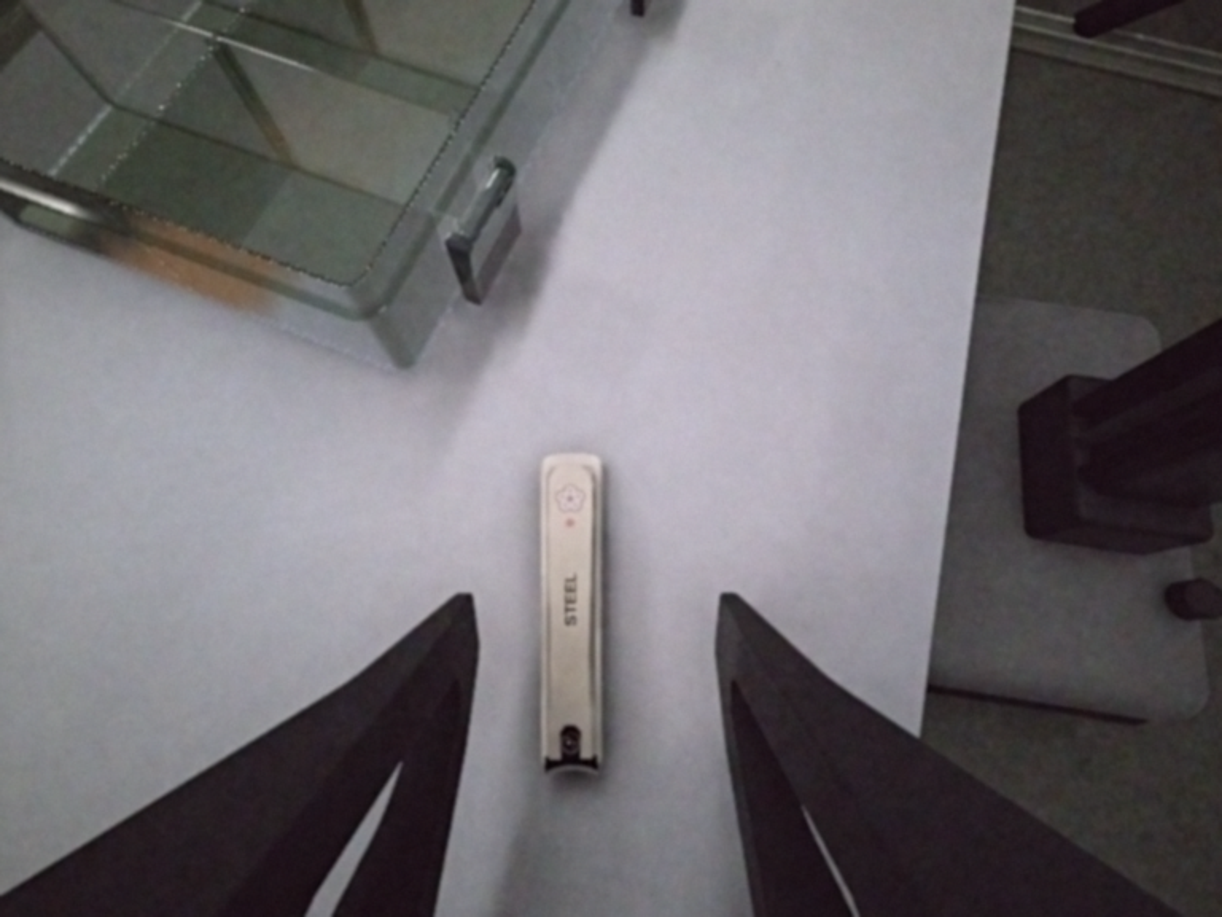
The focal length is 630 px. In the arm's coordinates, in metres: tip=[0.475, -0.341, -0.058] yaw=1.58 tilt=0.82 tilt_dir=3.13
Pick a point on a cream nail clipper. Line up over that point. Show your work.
Cream nail clipper: pixel (572, 572)
Where the gripper would land: (597, 627)
Offset right in the image ≈ -0.006 m
Offset up in the image ≈ 0.012 m
Image right, in the arm's axes = (cos(yaw), sin(yaw)) = (cos(1.58), sin(1.58)) = (-0.009, 1.000)
Image up, in the arm's axes = (-sin(yaw), cos(yaw)) = (-1.000, -0.009)
Move = offset right × image right + offset up × image up = -0.006 × (-0.009, 1.000) + 0.012 × (-1.000, -0.009) = (-0.012, -0.006) m
Goal = tip + move = (0.475, -0.341) + (-0.012, -0.006) = (0.463, -0.347) m
Length of the move = √((-0.012)² + (-0.006)²) = 0.013 m
Already lined up (within 0.02 m)? 0.013 < 0.02, so yes
